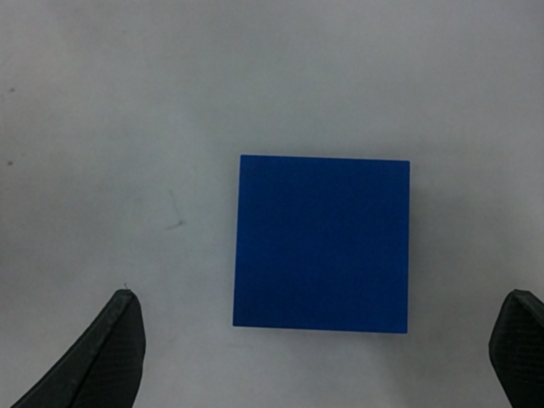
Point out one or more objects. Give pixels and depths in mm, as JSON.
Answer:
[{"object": "blue cube", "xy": [315, 223], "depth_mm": 145}]

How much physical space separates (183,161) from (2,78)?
0.08m

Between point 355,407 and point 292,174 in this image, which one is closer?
point 292,174

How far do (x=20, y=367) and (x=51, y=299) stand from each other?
2.8 centimetres

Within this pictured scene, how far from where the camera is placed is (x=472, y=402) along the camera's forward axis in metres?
0.19

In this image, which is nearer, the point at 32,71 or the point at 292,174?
the point at 292,174

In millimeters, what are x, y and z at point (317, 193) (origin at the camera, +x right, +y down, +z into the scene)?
(13, -3, 146)

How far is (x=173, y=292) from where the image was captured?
0.19 metres

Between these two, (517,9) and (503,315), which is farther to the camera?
(517,9)

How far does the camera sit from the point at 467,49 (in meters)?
0.20

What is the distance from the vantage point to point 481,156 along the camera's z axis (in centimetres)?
19.6

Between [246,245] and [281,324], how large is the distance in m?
0.03

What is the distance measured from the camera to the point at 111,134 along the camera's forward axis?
0.656ft

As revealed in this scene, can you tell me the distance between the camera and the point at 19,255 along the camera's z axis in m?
0.20

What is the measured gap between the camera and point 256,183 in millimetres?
147

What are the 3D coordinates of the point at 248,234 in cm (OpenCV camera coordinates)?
(-0.7, 0.9, 14.5)

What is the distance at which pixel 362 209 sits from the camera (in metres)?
0.15

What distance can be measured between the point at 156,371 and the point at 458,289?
0.392 ft
